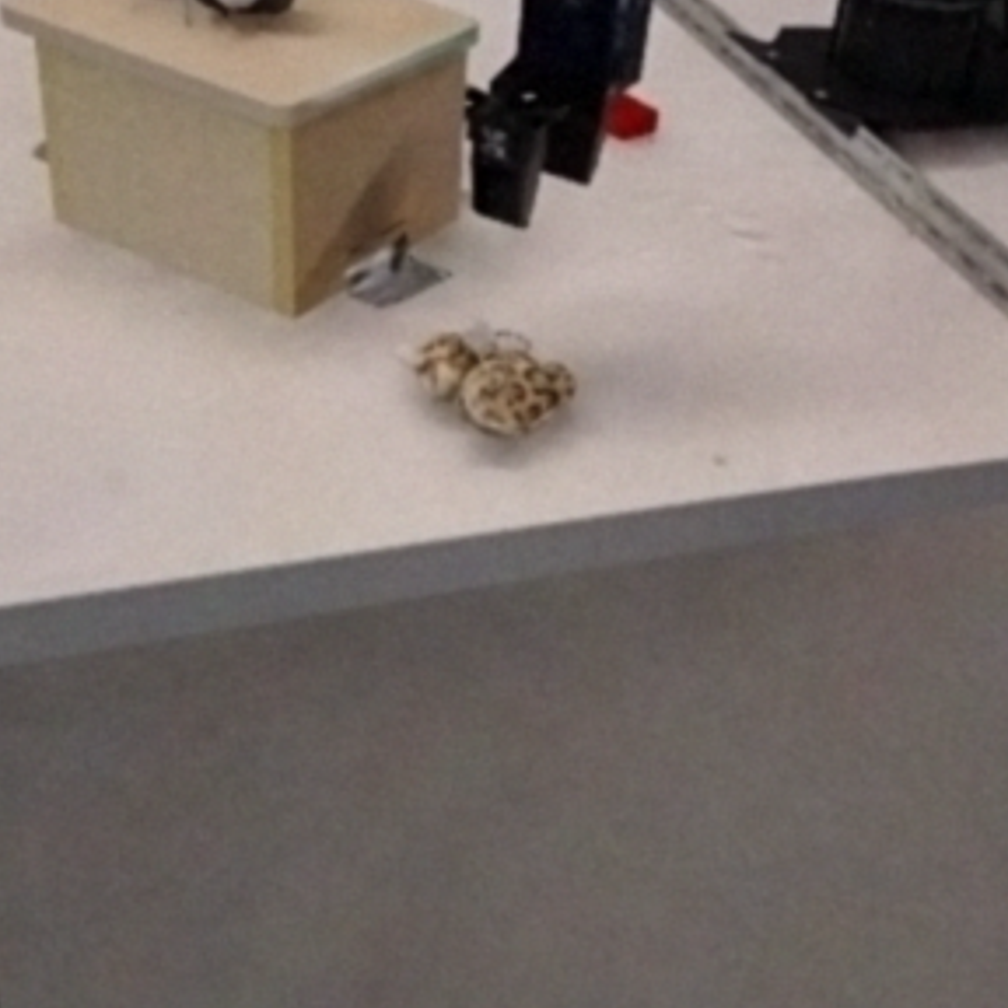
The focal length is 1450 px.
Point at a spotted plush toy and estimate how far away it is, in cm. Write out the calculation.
Location: (491, 407)
Edges: (433, 336), (545, 415)
Size in the image = √((545 − 433)² + (415 − 336)²) = 137 px
True size ≈ 5.7 cm
Distance = focal length × true size / size in the image = 1450 × 5.7 / 137 = 60.3 cm
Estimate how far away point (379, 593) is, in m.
0.539
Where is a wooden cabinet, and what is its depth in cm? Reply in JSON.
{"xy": [299, 113], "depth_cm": 58.4}
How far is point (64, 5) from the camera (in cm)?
62.5
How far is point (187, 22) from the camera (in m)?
0.624
